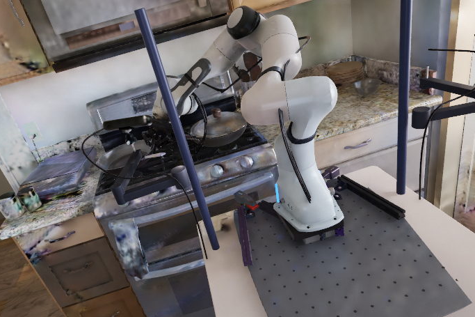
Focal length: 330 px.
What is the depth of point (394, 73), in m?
1.601
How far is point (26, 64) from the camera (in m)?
1.360
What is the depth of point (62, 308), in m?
1.529
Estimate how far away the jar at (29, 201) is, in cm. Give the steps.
Real span ≈ 10.2 cm
Edges: (23, 188), (34, 209)
Apparent span = √((34 − 23)² + (209 − 188)²) = 24 px
Distance = focal length × real span / apparent span = 330 × 10.2 / 24 = 140.2 cm
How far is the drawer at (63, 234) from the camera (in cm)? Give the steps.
Real span ≈ 33.6 cm
Edges: (20, 248), (99, 223)
Apparent span = √((99 − 20)² + (248 − 223)²) = 83 px
Distance = focal length × real span / apparent span = 330 × 33.6 / 83 = 133.6 cm
